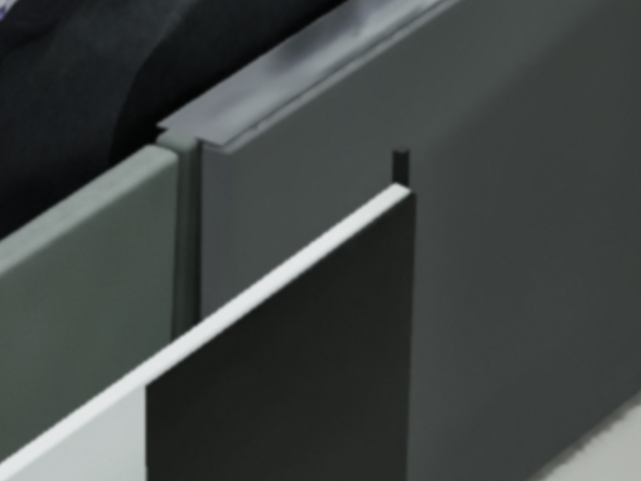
Q1. Looking at this photo, what's the depth of the spot at pixel column 291, row 305? No need to be exact.
A1. 3.3 m.

Q2. Camera-to-spot at pixel column 264, row 384 range? No need to be exact.
A2. 3.3 m.

Q3. Guess how far the spot at pixel column 56, row 376 is from the lens. No need to be exact.
A3. 3.7 m.

Q4. Along the viewing direction, how far away is the spot at pixel column 430, row 349? No need to be exact.
A4. 4.0 m.

Q5. What's the depth to the spot at pixel column 411, row 58? No need to be exact.
A5. 3.9 m.

Q6. Estimate depth: the spot at pixel column 501, row 54. No need to be exact.
A6. 4.0 m.

